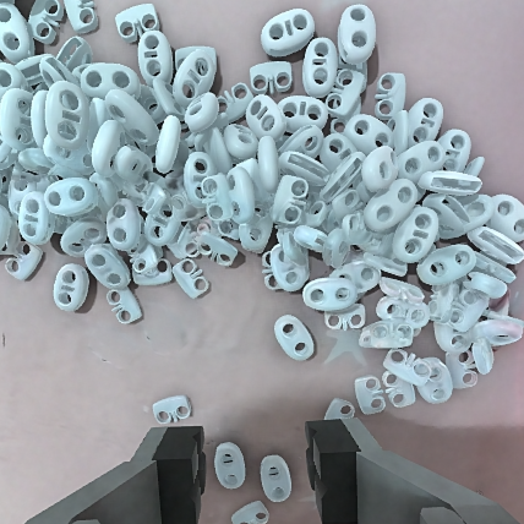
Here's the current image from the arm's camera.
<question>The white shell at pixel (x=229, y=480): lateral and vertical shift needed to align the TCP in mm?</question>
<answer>Left 11 mm, down 52 mm</answer>
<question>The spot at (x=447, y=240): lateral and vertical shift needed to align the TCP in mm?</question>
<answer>Right 87 mm, up 64 mm</answer>
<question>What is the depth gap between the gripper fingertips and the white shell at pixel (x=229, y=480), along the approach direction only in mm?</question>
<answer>52 mm</answer>
